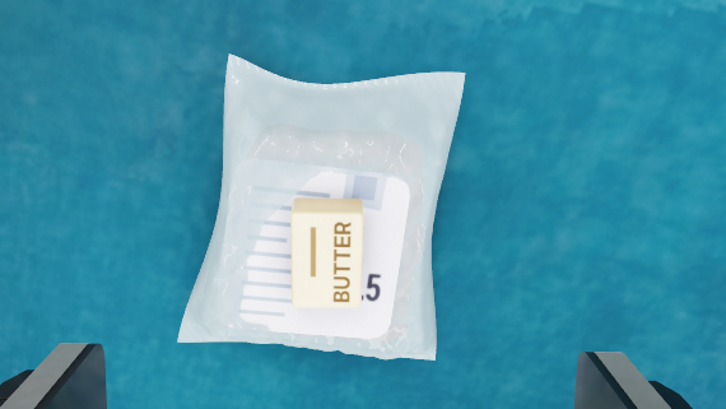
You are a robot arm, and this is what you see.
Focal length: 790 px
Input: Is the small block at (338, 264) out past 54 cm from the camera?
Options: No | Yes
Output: No
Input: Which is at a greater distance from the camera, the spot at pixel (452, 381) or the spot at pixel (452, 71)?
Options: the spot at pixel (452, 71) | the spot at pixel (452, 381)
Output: the spot at pixel (452, 381)
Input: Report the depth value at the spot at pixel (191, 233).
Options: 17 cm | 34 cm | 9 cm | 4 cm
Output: 34 cm
